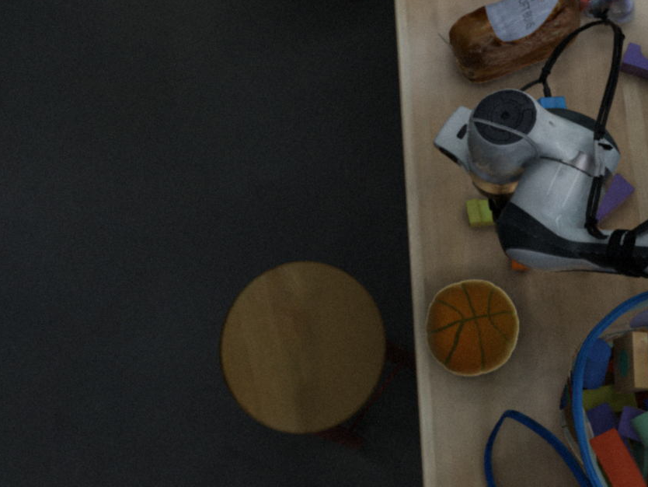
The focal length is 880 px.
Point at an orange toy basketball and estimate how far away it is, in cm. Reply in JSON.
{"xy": [466, 337], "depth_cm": 125.3}
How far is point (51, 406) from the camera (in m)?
2.463
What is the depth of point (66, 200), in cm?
262.2
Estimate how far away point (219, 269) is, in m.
2.500
